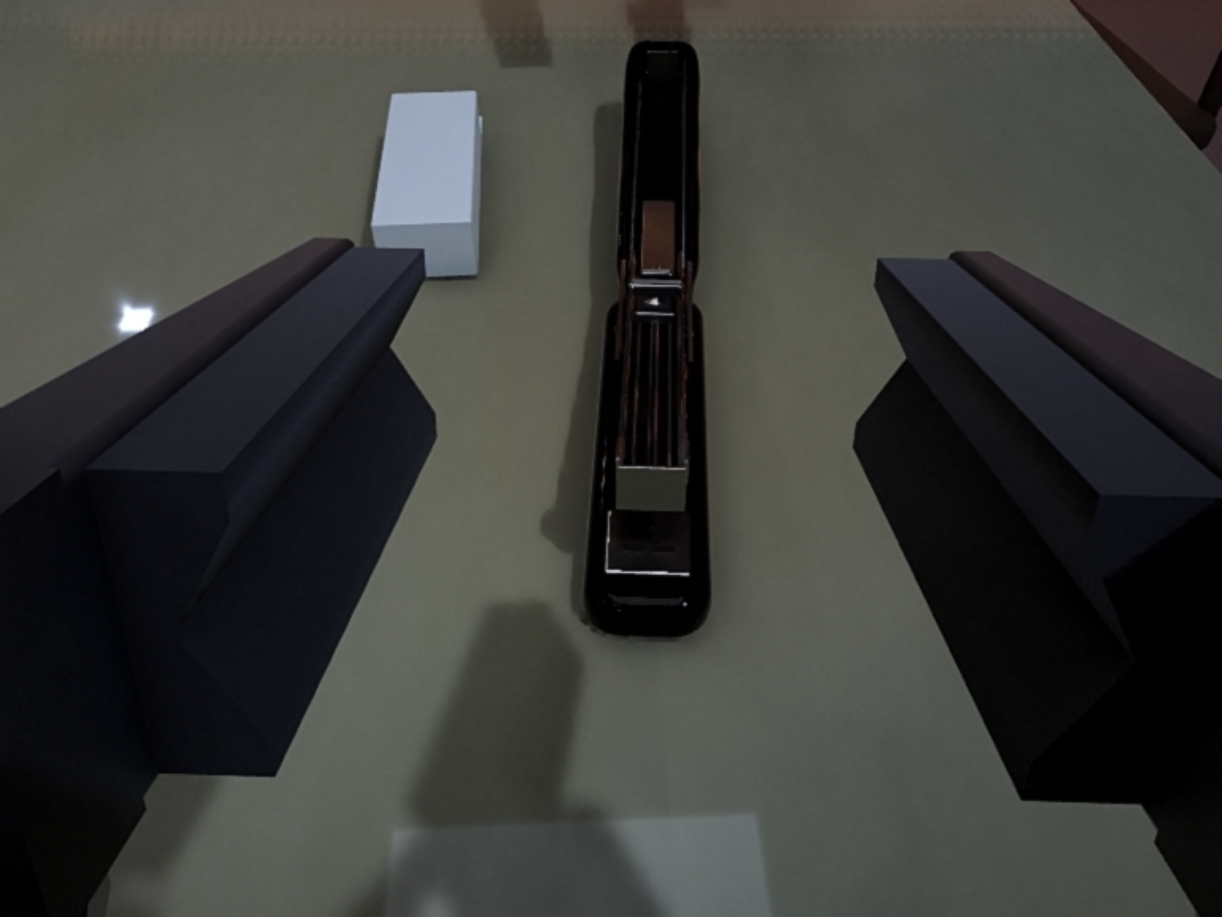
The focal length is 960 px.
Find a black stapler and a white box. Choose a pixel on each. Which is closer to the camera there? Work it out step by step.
Black stapler: at (656, 573), depth: about 20.9 cm
White box: at (446, 217), depth: about 28.5 cm
Comparison: 20.9 < 28.5
Closer: black stapler
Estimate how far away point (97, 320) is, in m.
0.286
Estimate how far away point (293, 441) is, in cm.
6.3
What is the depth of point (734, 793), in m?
0.188
